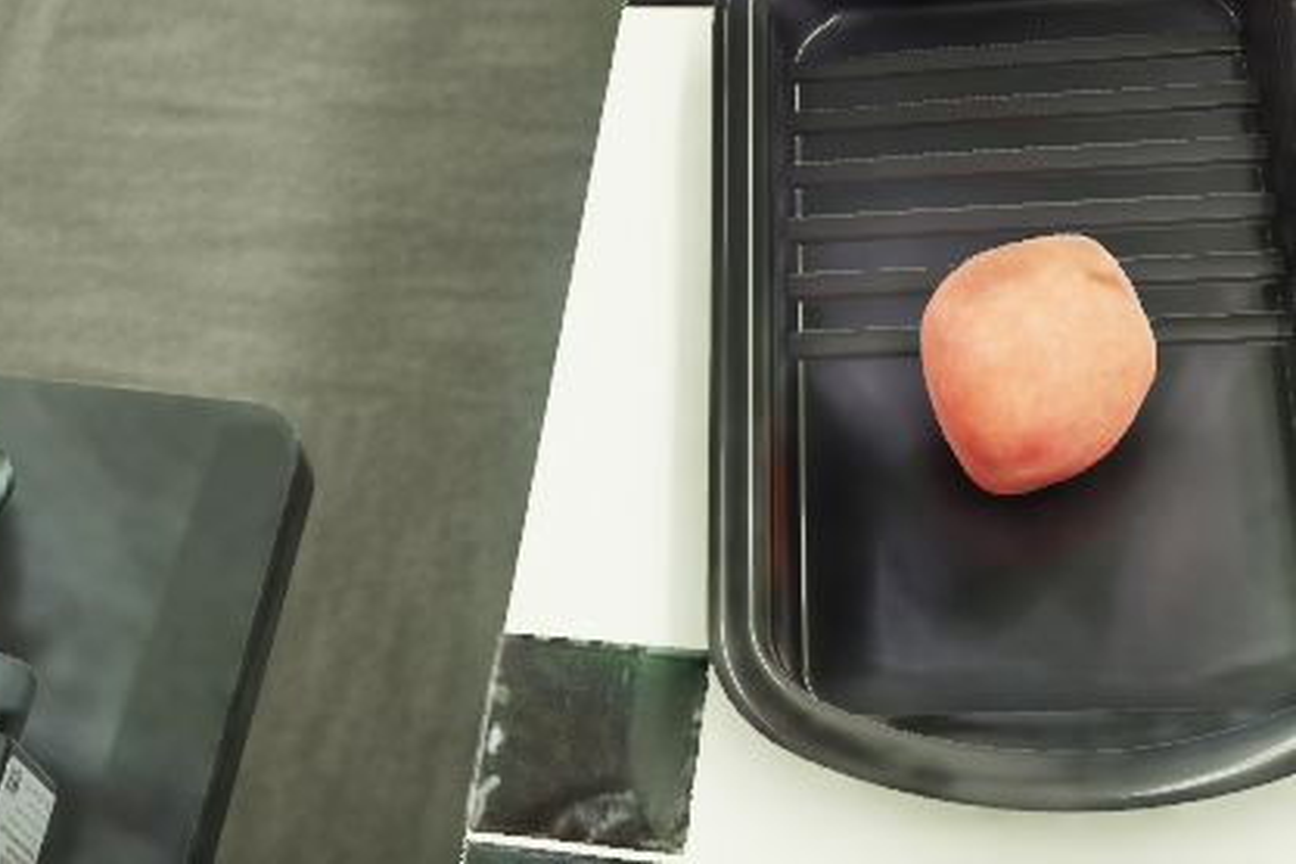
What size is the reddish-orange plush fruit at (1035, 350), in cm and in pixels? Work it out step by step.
Physical span ≈ 5.4 cm
Opposite edges: (1001, 245), (1076, 472)
Apparent span = sqrt((1076 - 1001)^2 + (472 - 245)^2) = 239 px
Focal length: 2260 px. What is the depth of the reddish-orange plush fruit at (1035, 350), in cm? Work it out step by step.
Depth = focal length * physical span / apparent span = 2260 * 5.4 / 239 = 51.1 cm
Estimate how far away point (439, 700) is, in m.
1.372
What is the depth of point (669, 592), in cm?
53.7
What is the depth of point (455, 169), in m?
1.564
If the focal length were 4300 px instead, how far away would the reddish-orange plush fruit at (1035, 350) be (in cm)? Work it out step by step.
Depth = focal length * physical span / apparent span = 4300 * 5.4 / 239 = 97.2 cm
